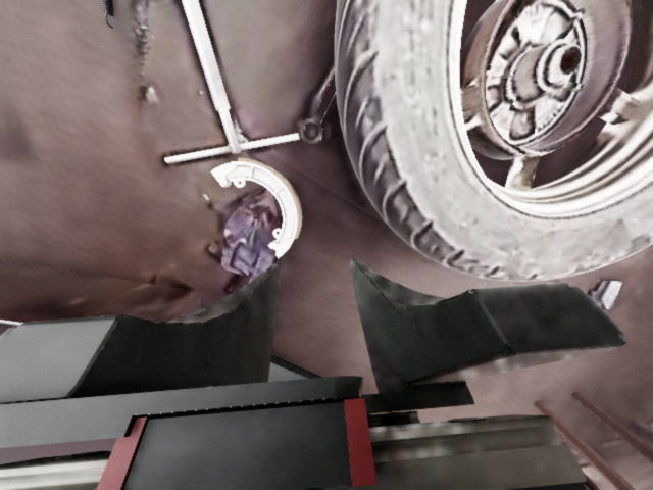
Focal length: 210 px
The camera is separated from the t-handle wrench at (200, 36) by eight inches.
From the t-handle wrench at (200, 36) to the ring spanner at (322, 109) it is five inches.
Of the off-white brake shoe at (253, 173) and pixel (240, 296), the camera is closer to pixel (240, 296).
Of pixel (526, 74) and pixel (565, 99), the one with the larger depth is pixel (565, 99).
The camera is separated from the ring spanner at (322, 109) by nine inches.
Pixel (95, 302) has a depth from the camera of nine inches.
